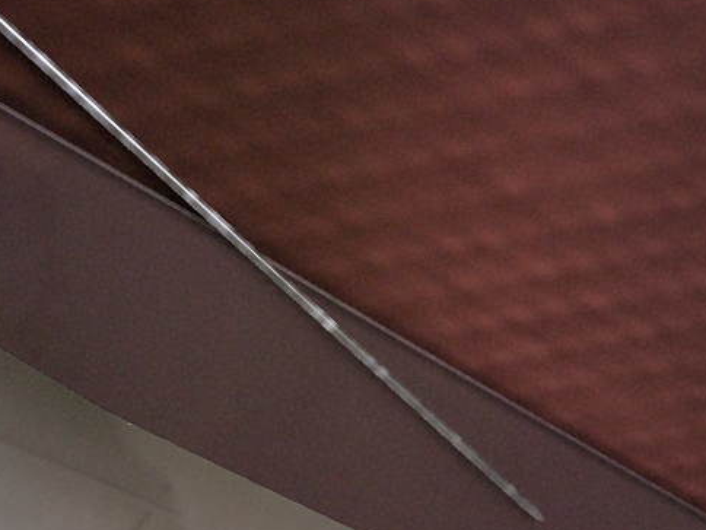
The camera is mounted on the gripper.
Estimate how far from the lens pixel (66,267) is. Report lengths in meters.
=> 0.216
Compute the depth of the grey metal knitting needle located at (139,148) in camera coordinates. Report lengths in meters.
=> 0.201
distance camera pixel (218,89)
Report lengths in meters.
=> 0.201
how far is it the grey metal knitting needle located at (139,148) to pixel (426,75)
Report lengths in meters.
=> 0.056
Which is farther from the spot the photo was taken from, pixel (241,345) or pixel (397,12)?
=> pixel (241,345)
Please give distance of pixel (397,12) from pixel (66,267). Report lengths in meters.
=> 0.084
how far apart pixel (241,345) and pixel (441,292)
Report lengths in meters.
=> 0.045
